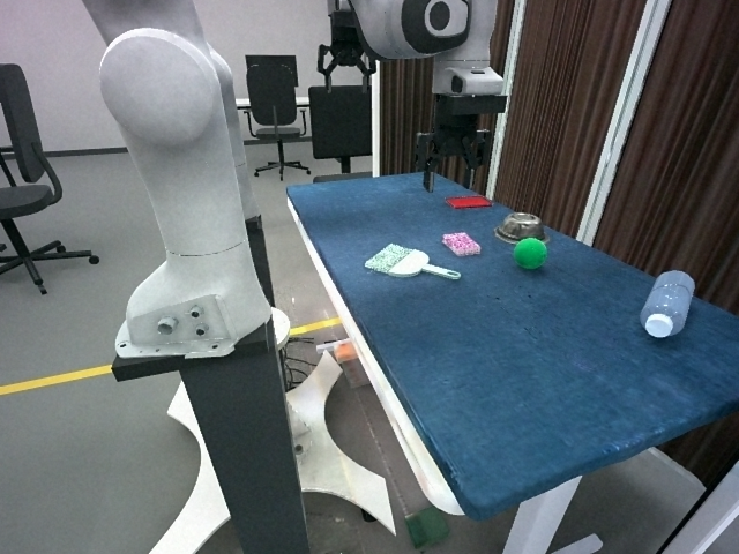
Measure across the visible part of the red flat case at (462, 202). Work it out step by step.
Physical size ≈ 13.9 cm
Endpoints: (445, 202), (491, 202)
Size in the image = 491 - 445 = 46 px
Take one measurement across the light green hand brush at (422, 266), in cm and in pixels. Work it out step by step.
Physical size ≈ 19.2 cm
Endpoints: (375, 255), (460, 276)
Size in the image = sqrt((460 - 375)^2 + (276 - 255)^2) = 88 px
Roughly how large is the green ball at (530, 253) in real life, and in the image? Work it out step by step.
Physical size ≈ 6.4 cm
Endpoints: (530, 237), (530, 268)
Size in the image = 268 - 237 = 31 px
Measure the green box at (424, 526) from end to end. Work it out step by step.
Physical size ≈ 10.3 cm
Endpoints: (408, 533), (444, 519)
Size in the image = sqrt((444 - 408)^2 + (533 - 519)^2) = 39 px
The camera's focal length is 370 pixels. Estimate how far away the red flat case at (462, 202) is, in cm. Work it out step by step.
Depth = focal length * physical size / size in the image = 370 * 13.9 / 46 = 111.8 cm
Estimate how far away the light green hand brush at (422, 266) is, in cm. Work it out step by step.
Depth = focal length * physical size / size in the image = 370 * 19.2 / 88 = 80.7 cm
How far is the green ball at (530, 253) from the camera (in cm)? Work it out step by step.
Depth = focal length * physical size / size in the image = 370 * 6.4 / 31 = 76.4 cm
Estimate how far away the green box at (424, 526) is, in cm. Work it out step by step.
Depth = focal length * physical size / size in the image = 370 * 10.3 / 39 = 97.7 cm
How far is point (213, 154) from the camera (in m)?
0.42
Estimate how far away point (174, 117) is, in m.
0.34
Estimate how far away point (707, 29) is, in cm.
74.3
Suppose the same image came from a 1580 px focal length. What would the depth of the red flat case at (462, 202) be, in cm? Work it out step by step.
Depth = focal length * physical size / size in the image = 1580 * 13.9 / 46 = 477.4 cm
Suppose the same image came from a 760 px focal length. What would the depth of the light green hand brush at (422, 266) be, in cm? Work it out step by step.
Depth = focal length * physical size / size in the image = 760 * 19.2 / 88 = 165.8 cm
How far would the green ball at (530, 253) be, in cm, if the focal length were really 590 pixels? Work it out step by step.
Depth = focal length * physical size / size in the image = 590 * 6.4 / 31 = 121.8 cm
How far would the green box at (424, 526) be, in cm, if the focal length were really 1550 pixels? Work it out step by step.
Depth = focal length * physical size / size in the image = 1550 * 10.3 / 39 = 409.4 cm
